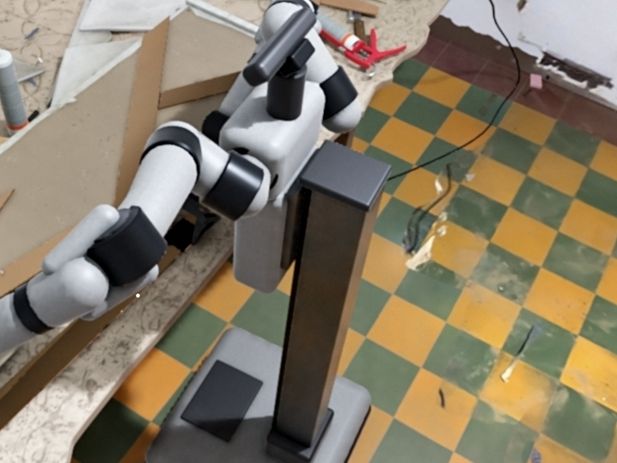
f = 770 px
How far is point column 208, row 290 from me, looking through this camera?
Answer: Looks like 8.4 feet.
Calculate the distance from point column 452, row 435 to point column 386, row 156.
Answer: Around 3.8 feet.
Depth of point column 452, row 435 from the viewer?
Answer: 7.7 feet or so.
